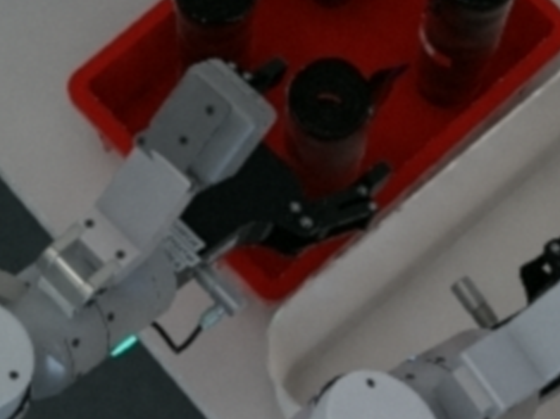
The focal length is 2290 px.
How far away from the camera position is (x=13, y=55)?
1364mm

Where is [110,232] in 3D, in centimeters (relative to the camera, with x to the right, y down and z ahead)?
(-7.8, 1.0, 106.3)

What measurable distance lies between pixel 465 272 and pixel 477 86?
0.359 feet

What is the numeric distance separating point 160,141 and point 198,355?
296mm

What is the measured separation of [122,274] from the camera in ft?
3.50

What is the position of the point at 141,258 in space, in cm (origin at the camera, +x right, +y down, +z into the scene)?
(-6.4, 2.3, 107.0)

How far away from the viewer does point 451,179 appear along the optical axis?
49.27 inches

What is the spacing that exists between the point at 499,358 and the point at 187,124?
0.18 metres

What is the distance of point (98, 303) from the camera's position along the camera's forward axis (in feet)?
3.55

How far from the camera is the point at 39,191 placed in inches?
52.75

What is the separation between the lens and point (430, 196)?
124.6 centimetres

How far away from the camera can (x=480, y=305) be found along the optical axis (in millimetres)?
1121

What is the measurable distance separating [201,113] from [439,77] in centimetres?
31.0

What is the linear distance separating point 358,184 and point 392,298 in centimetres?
15.3

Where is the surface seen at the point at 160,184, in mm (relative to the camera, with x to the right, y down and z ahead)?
(-54, -11, 1046)

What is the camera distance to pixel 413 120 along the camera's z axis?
135.6cm

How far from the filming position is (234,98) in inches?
40.51
